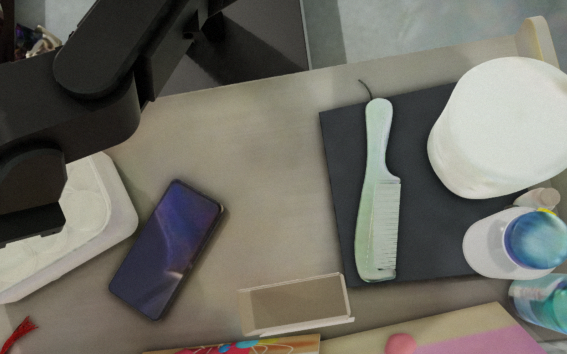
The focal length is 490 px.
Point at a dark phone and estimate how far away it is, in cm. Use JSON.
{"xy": [154, 291], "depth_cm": 56.0}
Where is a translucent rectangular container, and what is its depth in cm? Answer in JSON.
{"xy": [326, 306], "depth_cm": 53.3}
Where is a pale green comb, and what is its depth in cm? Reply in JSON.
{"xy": [382, 224], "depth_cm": 53.2}
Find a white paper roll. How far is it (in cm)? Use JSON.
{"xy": [524, 123], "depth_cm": 39.6}
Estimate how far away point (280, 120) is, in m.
0.587
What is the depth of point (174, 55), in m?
0.398
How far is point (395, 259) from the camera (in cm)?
52.3
